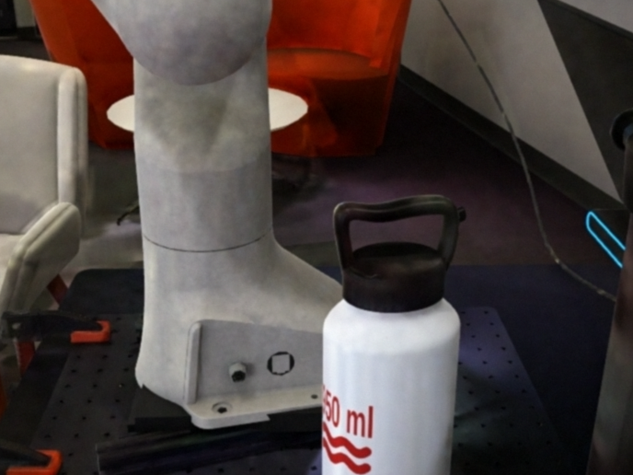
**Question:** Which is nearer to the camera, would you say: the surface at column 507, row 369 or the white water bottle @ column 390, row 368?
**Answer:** white water bottle @ column 390, row 368

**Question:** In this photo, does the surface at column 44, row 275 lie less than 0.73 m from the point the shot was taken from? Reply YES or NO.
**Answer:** NO

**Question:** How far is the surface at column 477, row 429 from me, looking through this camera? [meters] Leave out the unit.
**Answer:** 0.736

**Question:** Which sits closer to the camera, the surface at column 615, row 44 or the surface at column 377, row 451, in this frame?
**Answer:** surface at column 377, row 451

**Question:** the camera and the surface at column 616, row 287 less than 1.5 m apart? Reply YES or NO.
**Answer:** YES

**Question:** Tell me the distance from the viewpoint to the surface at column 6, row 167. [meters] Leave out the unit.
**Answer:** 1.944

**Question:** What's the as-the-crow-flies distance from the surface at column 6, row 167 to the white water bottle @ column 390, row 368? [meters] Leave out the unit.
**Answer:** 1.643

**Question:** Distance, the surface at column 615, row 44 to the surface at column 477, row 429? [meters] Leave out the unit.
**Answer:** 0.344

